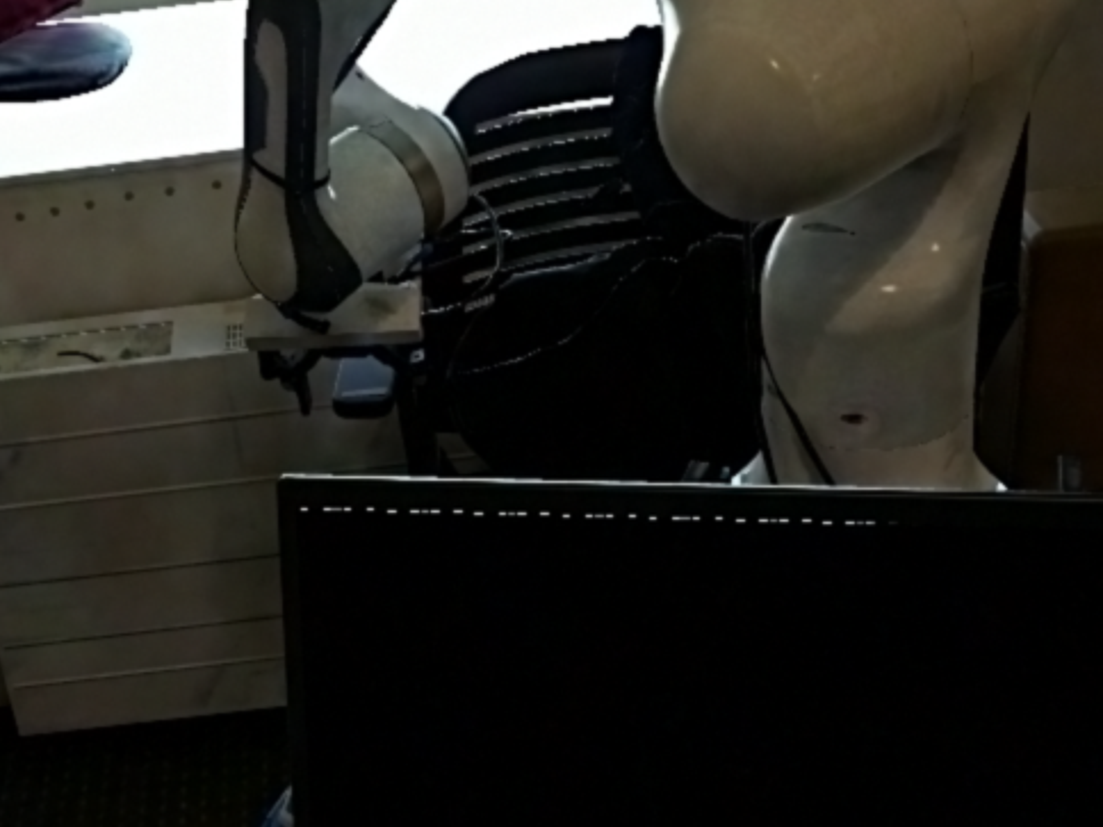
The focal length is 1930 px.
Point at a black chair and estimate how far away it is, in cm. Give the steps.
Position in the image: (575, 60)
Endpoints: (529, 52), (547, 136)
Span in pixels = √((547 - 529)² + (136 - 52)²) = 86 px
Actual span ≈ 7.5 cm
Distance = focal length · actual span / span in pixels = 1930 · 7.5 / 86 = 168.3 cm
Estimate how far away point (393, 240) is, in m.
1.334
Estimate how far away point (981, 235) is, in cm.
95.0
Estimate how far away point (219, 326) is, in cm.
195.3
